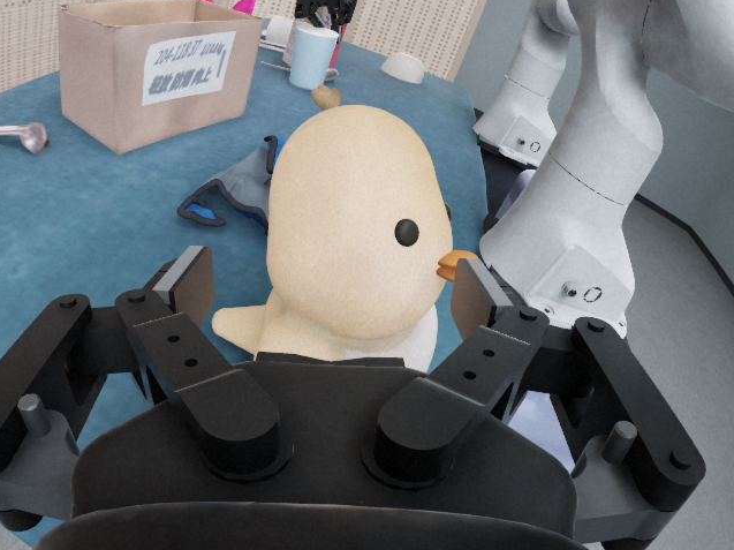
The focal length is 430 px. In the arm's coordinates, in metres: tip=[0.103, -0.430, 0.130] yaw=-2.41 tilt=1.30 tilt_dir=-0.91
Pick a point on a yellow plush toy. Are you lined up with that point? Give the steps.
Yellow plush toy: at (347, 218)
Going straight down, the gripper lands at: (296, 361)
Error right in the image ≈ 0.002 m
Error up in the image ≈ 0.020 m
Image right, in the arm's axes = (cos(yaw), sin(yaw)) = (cos(-2.41), sin(-2.41)) = (-0.744, -0.668)
Image up, in the arm's axes = (-sin(yaw), cos(yaw)) = (0.668, -0.744)
Move = error right × image right + error up × image up = 0.002 × (-0.744, -0.668) + 0.020 × (0.668, -0.744) = (0.012, -0.016) m
Goal = tip + move = (0.103, -0.430) + (0.012, -0.016) = (0.115, -0.446) m
Distance to move = √(0.012² + (-0.016)²) = 0.02000 m
Lined up (within 0.02 m)? 0.02000 ≥ 0.02, so no
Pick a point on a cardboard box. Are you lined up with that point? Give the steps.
Cardboard box: at (152, 90)
Going straight down, the gripper lands at: (296, 361)
Error right in the image ≈ -0.194 m
Error up in the image ≈ 0.322 m
Image right, in the arm's axes = (cos(yaw), sin(yaw)) = (cos(-2.41), sin(-2.41)) = (-0.744, -0.668)
Image up, in the arm's axes = (-sin(yaw), cos(yaw)) = (0.668, -0.744)
Move = error right × image right + error up × image up = -0.194 × (-0.744, -0.668) + 0.322 × (0.668, -0.744) = (0.359, -0.110) m
Goal = tip + move = (0.103, -0.430) + (0.359, -0.110) = (0.462, -0.540) m
Distance to move = √(0.359² + (-0.110)²) = 0.375 m
Lined up (within 0.02 m)? 0.375 ≥ 0.02, so no
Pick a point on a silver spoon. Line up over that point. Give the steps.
Silver spoon: at (35, 134)
Going straight down, the gripper lands at: (296, 361)
Error right in the image ≈ -0.310 m
Error up in the image ≈ 0.253 m
Image right, in the arm's axes = (cos(yaw), sin(yaw)) = (cos(-2.41), sin(-2.41)) = (-0.744, -0.668)
Image up, in the arm's axes = (-sin(yaw), cos(yaw)) = (0.668, -0.744)
Move = error right × image right + error up × image up = -0.310 × (-0.744, -0.668) + 0.253 × (0.668, -0.744) = (0.400, 0.019) m
Goal = tip + move = (0.103, -0.430) + (0.400, 0.019) = (0.503, -0.411) m
Distance to move = √(0.400² + 0.019²) = 0.400 m
Lined up already (within 0.02 m)? 0.400 ≥ 0.02, so no
